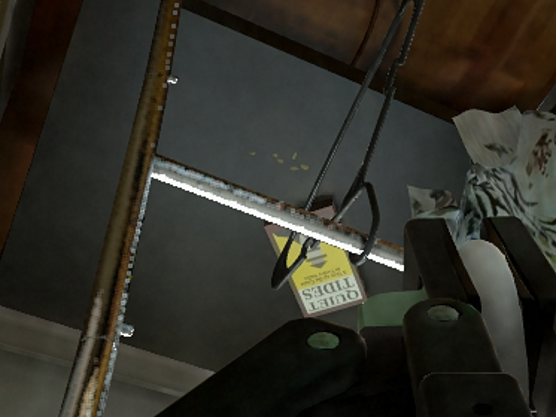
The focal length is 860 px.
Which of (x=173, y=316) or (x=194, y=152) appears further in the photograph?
(x=173, y=316)

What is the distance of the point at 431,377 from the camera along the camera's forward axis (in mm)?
103

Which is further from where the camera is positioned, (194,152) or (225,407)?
(194,152)

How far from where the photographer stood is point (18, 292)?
1.318 m

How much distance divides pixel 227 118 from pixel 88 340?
2.231ft

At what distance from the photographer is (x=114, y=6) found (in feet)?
3.509

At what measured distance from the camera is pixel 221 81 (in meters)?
1.127

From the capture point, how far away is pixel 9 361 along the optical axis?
70.06 inches

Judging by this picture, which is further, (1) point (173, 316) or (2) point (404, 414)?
(1) point (173, 316)

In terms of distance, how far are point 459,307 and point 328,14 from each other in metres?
1.475

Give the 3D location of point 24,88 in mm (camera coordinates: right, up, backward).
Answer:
(-474, 224, -1625)

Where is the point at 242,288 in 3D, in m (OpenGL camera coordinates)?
(-0.055, -0.123, -1.321)

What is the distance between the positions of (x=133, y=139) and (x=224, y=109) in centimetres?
45.4

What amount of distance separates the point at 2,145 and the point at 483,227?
163.8cm

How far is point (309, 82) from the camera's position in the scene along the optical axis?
3.709 feet

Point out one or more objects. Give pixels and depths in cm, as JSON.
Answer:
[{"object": "clothes rack", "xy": [124, 222], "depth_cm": 60.7}]

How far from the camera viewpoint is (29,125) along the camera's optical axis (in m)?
1.669

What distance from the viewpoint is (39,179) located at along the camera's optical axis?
120.6 cm
